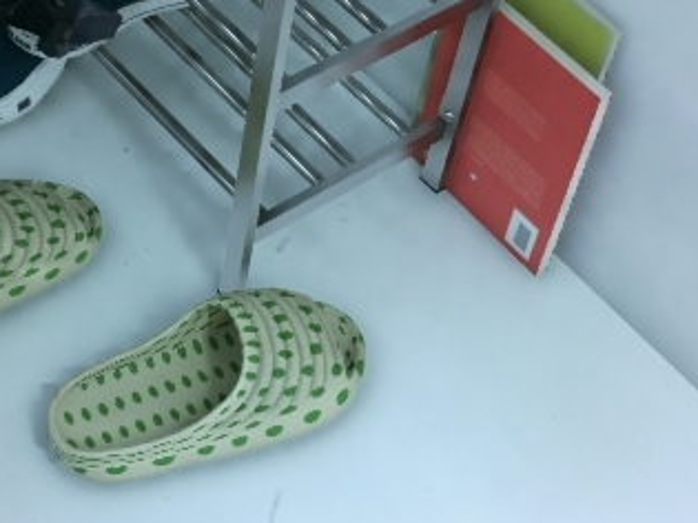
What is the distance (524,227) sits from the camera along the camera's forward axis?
1.285 meters

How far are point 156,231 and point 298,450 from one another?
0.233 metres

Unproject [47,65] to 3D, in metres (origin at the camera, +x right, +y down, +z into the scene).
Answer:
(-0.257, -0.168, 1.340)

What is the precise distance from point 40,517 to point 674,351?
508 mm

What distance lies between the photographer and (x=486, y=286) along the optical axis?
50.70 inches

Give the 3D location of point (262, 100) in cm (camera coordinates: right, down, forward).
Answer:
(-5.8, -10.8, 106.7)

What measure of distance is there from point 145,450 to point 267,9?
1.055 feet

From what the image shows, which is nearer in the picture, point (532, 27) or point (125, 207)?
point (532, 27)

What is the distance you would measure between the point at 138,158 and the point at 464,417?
35.7 centimetres

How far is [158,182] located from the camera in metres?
1.313

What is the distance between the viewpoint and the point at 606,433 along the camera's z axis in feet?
3.971

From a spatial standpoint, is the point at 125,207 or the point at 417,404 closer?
the point at 417,404

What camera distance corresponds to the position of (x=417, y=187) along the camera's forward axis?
4.426ft

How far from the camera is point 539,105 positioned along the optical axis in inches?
47.52

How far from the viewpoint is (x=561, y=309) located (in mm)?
1284

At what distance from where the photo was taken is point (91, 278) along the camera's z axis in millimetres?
1238
